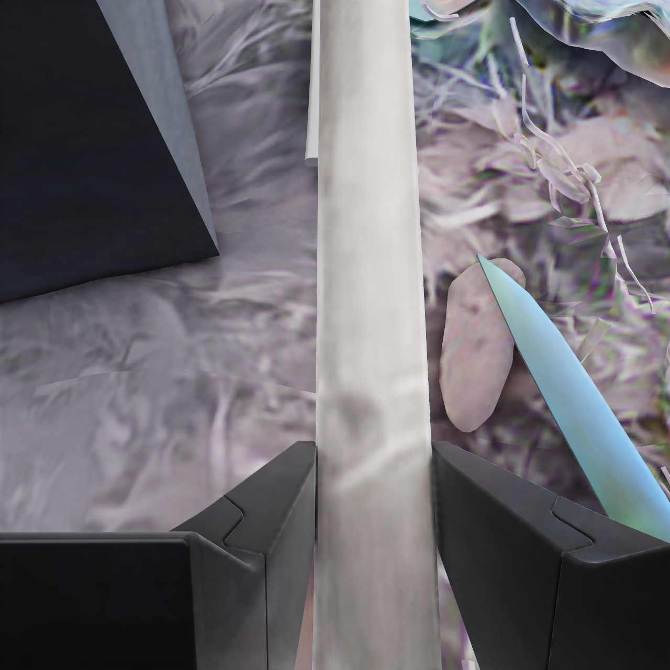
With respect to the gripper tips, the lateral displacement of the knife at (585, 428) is 71 millimetres to the right.
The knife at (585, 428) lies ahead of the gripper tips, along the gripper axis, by 40 millimetres.
